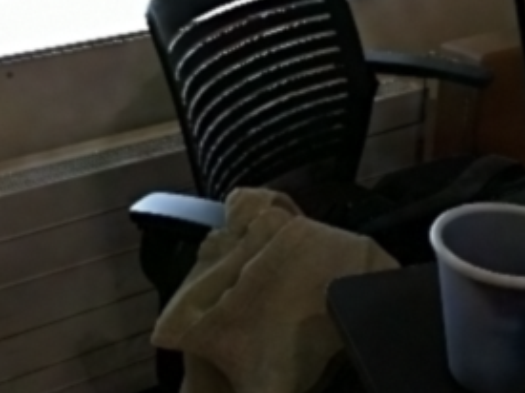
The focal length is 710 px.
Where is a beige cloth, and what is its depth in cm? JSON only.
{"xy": [273, 285], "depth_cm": 63.8}
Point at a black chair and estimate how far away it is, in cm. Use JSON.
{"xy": [174, 254], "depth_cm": 76.5}
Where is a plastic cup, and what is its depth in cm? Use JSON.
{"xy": [489, 294], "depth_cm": 39.7}
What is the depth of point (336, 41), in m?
1.072
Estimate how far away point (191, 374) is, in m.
0.710
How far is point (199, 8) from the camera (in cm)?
92.0
